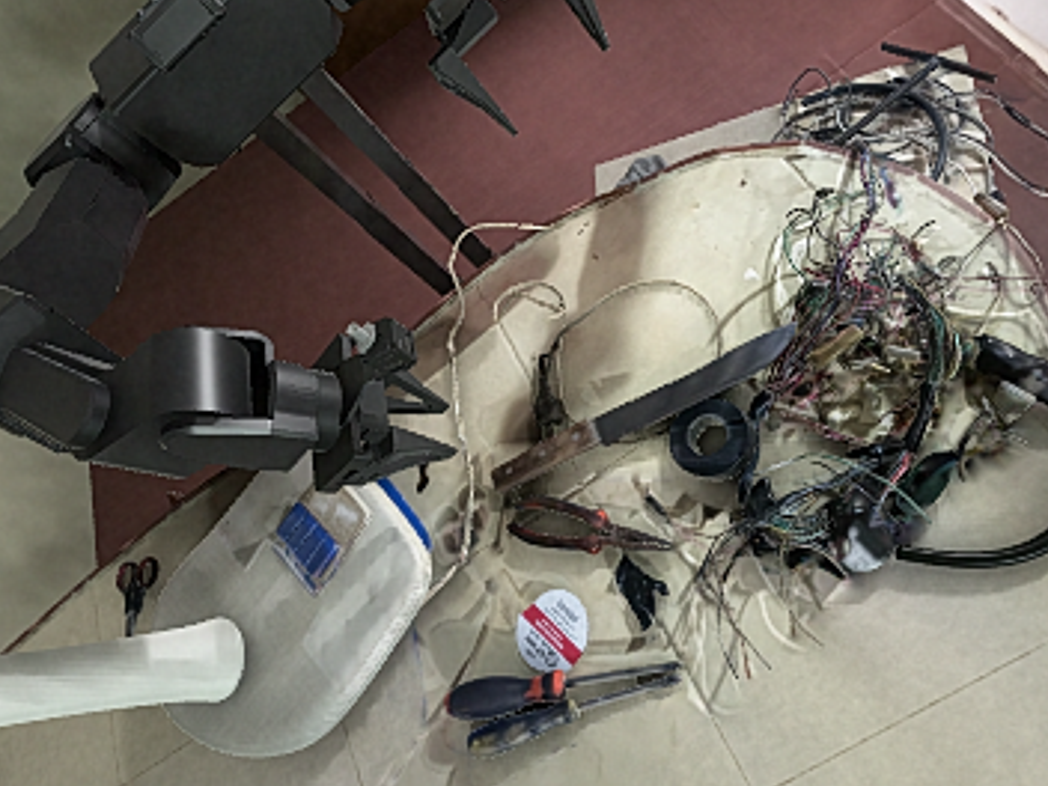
In this image, is the black electrical tape roll at (680, 445) narrower than 3.7 centimeters? Write 1 for yes and 0 for no.
0
depth of the multicoloured wiring harness at (1037, 379)
Report lengths in centimetres. Round it. Leave out the unit.
46
